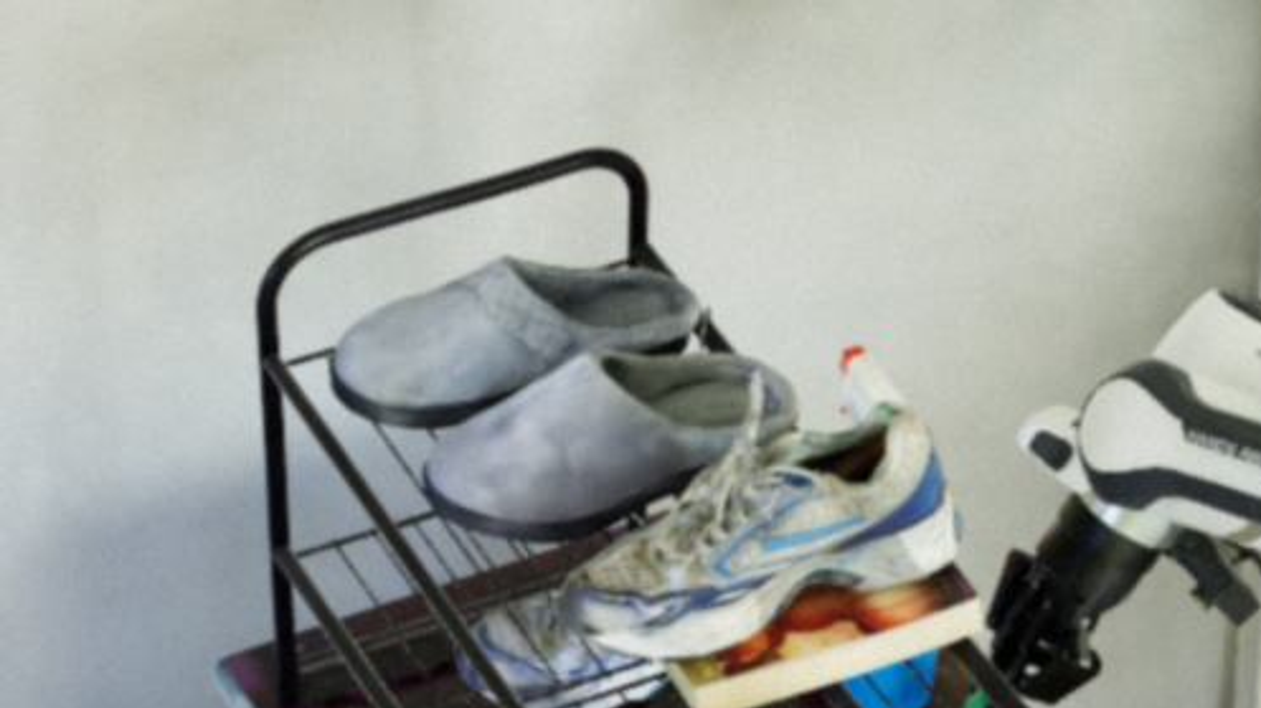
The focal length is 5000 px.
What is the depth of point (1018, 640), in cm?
347.3
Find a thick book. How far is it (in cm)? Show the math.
Location: (772, 661)
Edge pixels: (674, 682), (971, 583)
Size in pixels = √((971 − 674)² + (682 − 583)²) = 313 px
Real size ≈ 20.8 cm
Depth = focal length × real size / size in pixels = 5000 × 20.8 / 313 = 332.3 cm
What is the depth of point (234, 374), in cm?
384.6
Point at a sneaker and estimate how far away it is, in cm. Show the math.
Location: (896, 516)
Edge pixels: (573, 571), (933, 440)
Size in pixels = √((933 − 573)² + (571 − 440)²) = 383 px
Real size ≈ 24.4 cm
Depth = focal length × real size / size in pixels = 5000 × 24.4 / 383 = 318.5 cm
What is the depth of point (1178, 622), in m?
4.565
